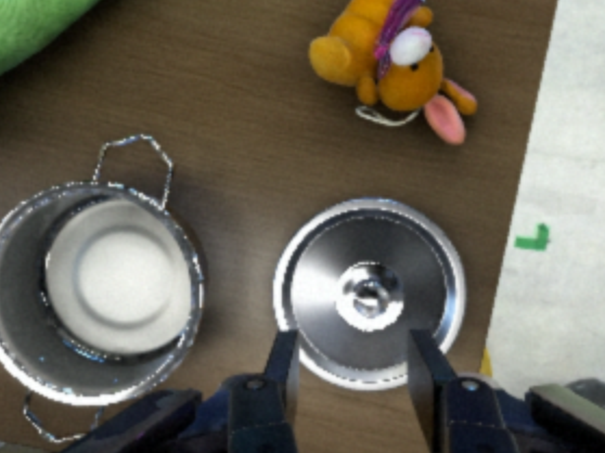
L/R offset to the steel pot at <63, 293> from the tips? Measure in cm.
14.6 centimetres to the left.

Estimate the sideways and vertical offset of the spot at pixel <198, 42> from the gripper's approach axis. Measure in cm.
7.6 centimetres to the left and 13.3 centimetres up.

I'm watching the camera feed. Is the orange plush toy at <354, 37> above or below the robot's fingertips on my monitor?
Above.

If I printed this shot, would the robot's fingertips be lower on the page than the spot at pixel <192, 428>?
No.

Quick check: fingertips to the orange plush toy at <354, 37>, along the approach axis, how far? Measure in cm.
Approximately 3.1 centimetres.

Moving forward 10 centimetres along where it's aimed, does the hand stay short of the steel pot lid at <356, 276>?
No.

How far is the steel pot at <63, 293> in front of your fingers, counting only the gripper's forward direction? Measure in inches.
Approximately 2.4 inches.

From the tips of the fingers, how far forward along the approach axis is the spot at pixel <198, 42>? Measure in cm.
Approximately 6.2 centimetres.

